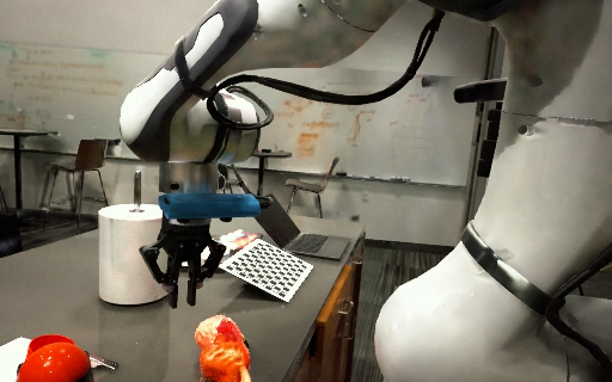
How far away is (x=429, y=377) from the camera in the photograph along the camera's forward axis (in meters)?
0.313

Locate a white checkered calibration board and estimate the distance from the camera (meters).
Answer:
[277,283], 1.180 meters

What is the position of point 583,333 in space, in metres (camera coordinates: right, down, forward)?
(0.197, 0.101, 0.306)

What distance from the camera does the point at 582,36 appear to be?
0.829ft

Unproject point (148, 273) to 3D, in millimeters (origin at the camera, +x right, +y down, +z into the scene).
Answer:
(-371, 196, 1016)

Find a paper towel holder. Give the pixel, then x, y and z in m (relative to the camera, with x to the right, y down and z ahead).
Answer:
[138,176], at (-0.406, -0.036, 1.040)

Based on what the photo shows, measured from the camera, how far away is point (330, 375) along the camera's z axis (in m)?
1.425

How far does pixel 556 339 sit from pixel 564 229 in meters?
0.086

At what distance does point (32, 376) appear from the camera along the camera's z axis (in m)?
0.579

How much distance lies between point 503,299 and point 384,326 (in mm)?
96

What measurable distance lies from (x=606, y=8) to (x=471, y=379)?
25.0 centimetres

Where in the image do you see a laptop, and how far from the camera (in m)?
(330,251), 1.547 m

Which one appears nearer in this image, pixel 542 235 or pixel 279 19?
pixel 542 235

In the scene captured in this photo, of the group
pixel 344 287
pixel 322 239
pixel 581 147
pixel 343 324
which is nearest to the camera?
pixel 581 147

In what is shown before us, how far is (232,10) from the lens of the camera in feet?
1.349

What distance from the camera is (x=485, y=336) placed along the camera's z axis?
0.298 meters

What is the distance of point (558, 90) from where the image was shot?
0.864 ft

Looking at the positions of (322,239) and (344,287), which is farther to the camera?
(322,239)

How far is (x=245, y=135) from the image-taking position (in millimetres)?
571

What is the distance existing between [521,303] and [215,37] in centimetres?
35.2
